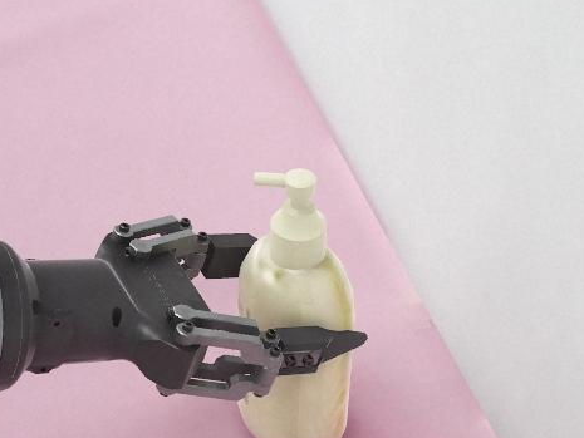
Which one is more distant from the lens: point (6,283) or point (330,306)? point (330,306)
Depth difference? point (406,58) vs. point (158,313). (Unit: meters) about 0.162 m
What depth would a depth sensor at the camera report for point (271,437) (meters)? about 0.718 m
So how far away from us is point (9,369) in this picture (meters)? about 0.575 m
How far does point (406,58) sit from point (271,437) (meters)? about 0.235 m
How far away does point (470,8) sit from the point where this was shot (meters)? about 0.682 m
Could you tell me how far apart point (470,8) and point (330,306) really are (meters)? about 0.168 m
